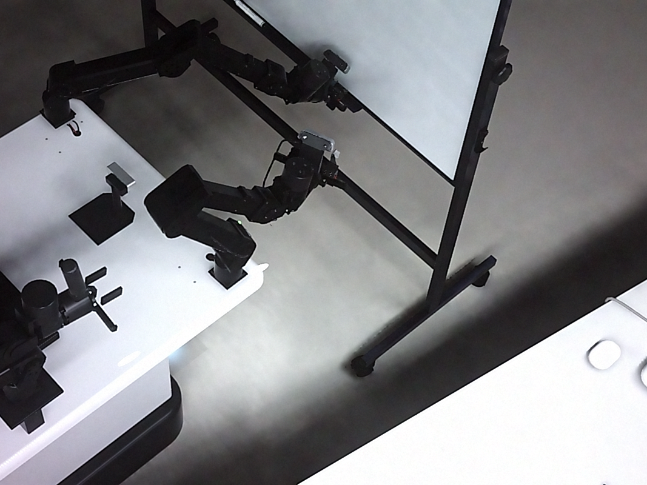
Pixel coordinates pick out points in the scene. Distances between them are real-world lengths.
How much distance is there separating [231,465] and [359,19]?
3.927 ft

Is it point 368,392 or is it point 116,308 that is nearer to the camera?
point 116,308

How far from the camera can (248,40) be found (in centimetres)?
393.4

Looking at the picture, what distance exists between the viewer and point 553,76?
3944mm

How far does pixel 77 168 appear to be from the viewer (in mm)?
2690

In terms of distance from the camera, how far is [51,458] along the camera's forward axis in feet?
8.88

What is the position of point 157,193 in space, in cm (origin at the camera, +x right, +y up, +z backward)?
(-31.7, 9.4, -223.5)

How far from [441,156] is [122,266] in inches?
31.55

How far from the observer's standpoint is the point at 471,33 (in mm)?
2439

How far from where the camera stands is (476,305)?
11.174 ft

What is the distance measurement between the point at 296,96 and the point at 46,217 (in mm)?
647

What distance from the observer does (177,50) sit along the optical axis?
260.3 centimetres

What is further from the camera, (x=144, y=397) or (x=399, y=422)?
(x=399, y=422)

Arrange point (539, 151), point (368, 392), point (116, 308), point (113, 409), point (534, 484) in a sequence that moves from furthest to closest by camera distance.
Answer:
point (539, 151) > point (368, 392) > point (113, 409) > point (116, 308) > point (534, 484)

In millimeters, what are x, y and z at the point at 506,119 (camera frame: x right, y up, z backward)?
(594, 398, -3819)

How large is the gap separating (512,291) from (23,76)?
1696mm

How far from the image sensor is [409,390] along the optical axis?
10.612 ft

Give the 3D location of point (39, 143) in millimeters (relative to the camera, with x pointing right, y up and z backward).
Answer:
(-662, 229, -2725)

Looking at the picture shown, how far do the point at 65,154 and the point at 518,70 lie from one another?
179.4 centimetres

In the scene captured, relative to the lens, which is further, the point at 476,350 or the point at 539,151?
the point at 539,151

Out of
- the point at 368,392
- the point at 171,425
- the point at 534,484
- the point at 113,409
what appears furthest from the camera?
the point at 368,392

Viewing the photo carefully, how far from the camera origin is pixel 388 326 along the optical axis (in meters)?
3.34

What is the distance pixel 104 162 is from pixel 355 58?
651 millimetres
